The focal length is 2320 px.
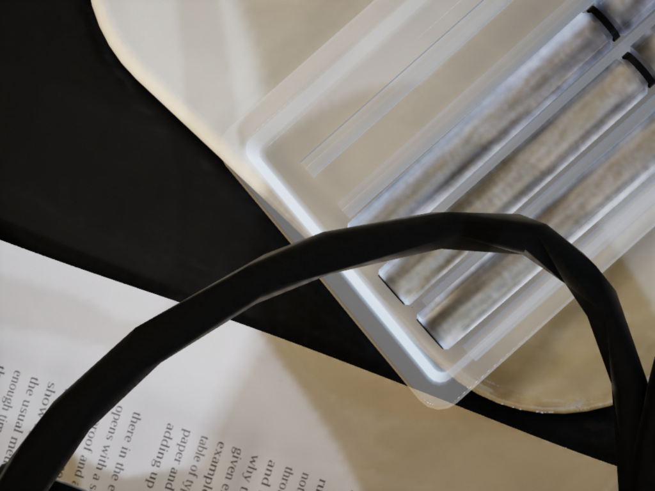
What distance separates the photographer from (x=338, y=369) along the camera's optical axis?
54.2 cm

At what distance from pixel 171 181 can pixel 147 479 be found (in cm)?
7.1

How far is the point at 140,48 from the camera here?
54.3 cm

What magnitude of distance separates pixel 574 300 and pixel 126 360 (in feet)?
0.890

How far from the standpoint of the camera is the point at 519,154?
0.516 metres

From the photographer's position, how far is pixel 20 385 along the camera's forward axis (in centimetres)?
54.4

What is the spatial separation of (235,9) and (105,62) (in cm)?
3.6

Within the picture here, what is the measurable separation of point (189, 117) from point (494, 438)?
0.338 ft

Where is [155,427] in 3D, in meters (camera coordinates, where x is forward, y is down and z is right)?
(0.543, 0.043, -0.040)

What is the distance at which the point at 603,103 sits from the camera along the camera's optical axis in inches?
20.22

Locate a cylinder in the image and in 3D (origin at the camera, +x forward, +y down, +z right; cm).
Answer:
[585,116], at (51.4, -2.9, 5.7)

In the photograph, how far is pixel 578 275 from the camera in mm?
327

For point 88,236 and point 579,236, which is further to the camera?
point 88,236

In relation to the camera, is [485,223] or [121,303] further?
[121,303]

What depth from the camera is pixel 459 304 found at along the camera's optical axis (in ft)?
1.691

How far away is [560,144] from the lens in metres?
0.514

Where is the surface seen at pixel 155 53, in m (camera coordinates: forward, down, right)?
(0.542, -0.045, -0.040)

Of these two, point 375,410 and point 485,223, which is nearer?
point 485,223
